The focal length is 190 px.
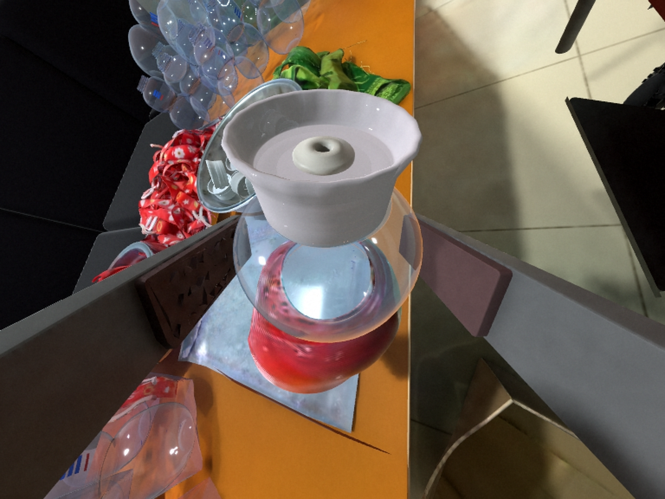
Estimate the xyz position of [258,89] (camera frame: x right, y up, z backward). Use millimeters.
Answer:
(-136, 293, -353)

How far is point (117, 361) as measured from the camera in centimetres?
3.5

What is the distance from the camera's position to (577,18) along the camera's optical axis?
297 millimetres

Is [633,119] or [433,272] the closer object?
[433,272]

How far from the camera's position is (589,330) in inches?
1.16

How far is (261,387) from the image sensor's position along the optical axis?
245 mm

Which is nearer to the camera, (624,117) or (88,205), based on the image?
(624,117)

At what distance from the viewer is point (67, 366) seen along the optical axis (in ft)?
0.093

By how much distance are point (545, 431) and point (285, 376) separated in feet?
1.617

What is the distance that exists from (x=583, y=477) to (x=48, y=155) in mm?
1730

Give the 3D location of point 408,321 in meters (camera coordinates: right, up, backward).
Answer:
(0.079, -0.075, -0.200)

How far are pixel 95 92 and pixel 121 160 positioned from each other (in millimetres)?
302

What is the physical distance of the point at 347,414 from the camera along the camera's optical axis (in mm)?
199

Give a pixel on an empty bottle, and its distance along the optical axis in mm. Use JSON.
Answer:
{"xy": [203, 39], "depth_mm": 344}

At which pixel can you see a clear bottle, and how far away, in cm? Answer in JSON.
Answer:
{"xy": [391, 256], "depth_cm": 5.8}

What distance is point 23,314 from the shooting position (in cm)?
71.1

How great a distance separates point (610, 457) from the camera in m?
0.028

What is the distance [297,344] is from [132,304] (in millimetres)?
70

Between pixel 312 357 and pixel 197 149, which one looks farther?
pixel 197 149
